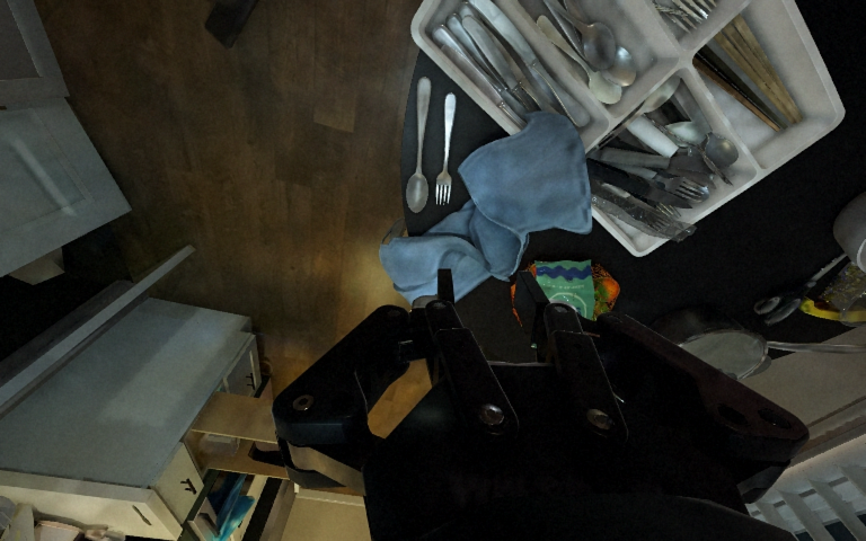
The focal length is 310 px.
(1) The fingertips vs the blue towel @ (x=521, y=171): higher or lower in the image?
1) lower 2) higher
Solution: 1)
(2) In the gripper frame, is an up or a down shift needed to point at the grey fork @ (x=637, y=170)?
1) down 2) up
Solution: 2)
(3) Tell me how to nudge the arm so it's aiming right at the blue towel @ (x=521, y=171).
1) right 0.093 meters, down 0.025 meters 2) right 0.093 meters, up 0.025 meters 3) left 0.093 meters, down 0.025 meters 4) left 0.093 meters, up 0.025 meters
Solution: 2)
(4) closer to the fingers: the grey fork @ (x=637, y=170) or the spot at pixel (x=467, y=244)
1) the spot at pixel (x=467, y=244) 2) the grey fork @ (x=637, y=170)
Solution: 1)
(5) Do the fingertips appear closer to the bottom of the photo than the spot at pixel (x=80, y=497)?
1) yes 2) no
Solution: 2)
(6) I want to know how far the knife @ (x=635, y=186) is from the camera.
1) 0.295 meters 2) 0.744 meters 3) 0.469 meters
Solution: 3)
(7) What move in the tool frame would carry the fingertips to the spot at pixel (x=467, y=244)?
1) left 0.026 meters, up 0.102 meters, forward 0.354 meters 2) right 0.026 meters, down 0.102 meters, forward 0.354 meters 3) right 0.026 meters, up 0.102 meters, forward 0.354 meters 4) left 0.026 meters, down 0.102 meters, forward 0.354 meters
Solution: 2)
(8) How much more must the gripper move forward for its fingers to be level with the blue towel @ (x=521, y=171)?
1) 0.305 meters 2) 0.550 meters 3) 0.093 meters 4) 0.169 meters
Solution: 1)
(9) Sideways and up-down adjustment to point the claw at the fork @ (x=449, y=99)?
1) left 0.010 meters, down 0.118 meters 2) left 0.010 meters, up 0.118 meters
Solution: 2)
